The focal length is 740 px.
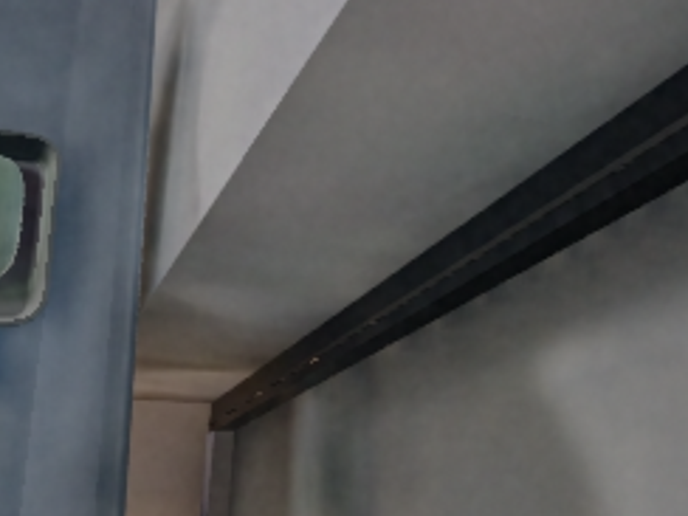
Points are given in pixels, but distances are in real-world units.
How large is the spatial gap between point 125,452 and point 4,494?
73 millimetres

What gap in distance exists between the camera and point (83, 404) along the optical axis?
1.508 ft

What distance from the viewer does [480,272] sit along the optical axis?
38.8 cm

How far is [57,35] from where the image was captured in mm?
564

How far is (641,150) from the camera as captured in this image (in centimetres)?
28.3

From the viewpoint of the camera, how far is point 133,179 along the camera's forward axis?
0.505 m

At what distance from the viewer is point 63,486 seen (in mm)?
451

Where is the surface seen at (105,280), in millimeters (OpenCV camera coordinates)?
(-143, 10, 480)

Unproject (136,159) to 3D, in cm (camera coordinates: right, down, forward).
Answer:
(-13.5, -6.9, 51.0)

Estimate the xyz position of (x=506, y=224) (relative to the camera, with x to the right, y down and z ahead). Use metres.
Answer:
(0.084, -0.019, 0.371)

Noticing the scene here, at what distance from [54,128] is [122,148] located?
0.068m

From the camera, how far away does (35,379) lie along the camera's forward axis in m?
0.487

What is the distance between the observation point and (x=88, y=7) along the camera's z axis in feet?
1.877

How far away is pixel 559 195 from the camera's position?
0.332 m
